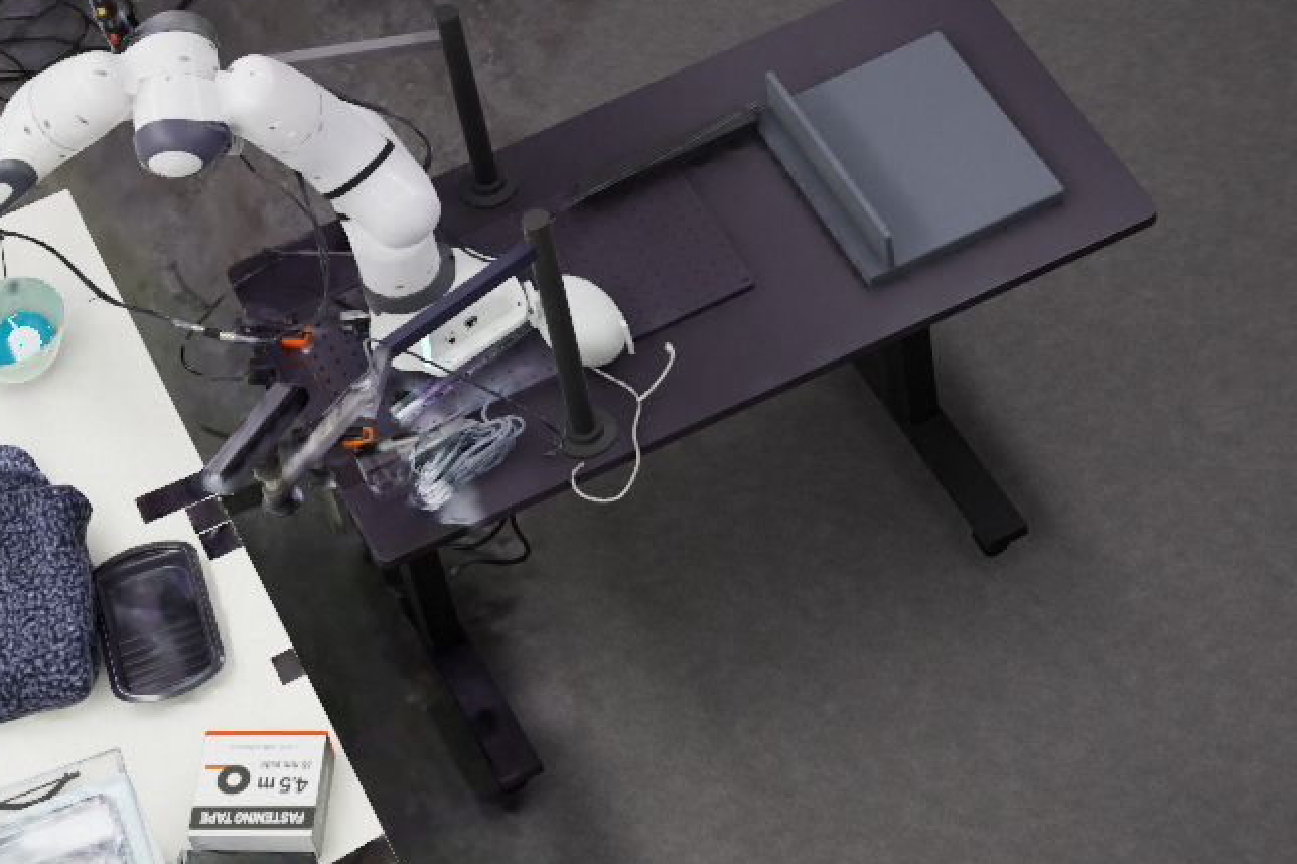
| the black ribbed tray physical width | 0.16m. |
| range the black ribbed tray near (x=135, y=629) to the grey flat square panel near (x=889, y=137) | 1.29m. |
